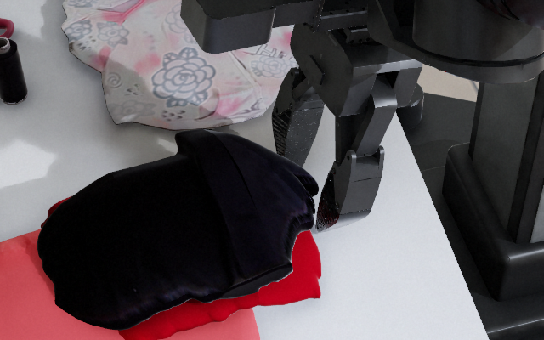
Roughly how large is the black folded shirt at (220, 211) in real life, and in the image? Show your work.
Real span ≈ 20.5 cm
Edge pixels: (42, 262), (317, 184)
Span in pixels = √((317 - 42)² + (262 - 184)²) = 286 px
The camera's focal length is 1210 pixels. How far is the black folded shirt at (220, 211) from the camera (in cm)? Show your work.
Distance = focal length · real span / span in pixels = 1210 · 20.5 / 286 = 86.7 cm
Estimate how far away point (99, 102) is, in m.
0.992
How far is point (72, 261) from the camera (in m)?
0.827
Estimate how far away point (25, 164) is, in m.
0.948
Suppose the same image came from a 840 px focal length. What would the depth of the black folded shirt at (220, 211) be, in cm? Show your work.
Distance = focal length · real span / span in pixels = 840 · 20.5 / 286 = 60.2 cm
